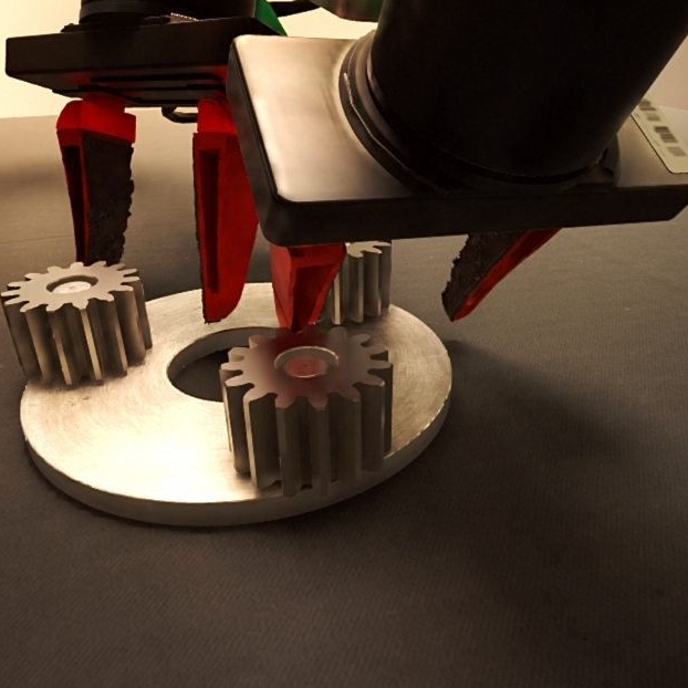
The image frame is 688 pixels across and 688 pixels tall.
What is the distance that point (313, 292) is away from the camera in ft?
0.583

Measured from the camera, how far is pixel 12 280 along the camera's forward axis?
298 mm

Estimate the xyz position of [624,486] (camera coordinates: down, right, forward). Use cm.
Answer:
(3.7, 7.3, 16.2)

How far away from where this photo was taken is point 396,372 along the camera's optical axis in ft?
0.655

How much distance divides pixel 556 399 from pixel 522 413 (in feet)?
0.048

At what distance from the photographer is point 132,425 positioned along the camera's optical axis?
0.176 metres

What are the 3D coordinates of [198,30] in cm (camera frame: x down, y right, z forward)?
(-9.1, -4.2, 17.9)

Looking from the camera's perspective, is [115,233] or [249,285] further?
[249,285]

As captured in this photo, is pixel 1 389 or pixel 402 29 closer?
pixel 402 29

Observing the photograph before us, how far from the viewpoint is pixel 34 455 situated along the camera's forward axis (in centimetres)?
16.9

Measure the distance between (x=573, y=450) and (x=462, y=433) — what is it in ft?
0.102

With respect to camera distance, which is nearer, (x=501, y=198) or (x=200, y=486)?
(x=501, y=198)

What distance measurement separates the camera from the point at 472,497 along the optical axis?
159 mm

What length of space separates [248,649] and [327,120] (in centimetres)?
10.8

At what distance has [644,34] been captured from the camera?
3.88 inches

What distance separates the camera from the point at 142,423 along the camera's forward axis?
17.7 centimetres

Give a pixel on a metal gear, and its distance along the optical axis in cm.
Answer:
(86, 326), 18.6 cm

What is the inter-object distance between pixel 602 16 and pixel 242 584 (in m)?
0.127
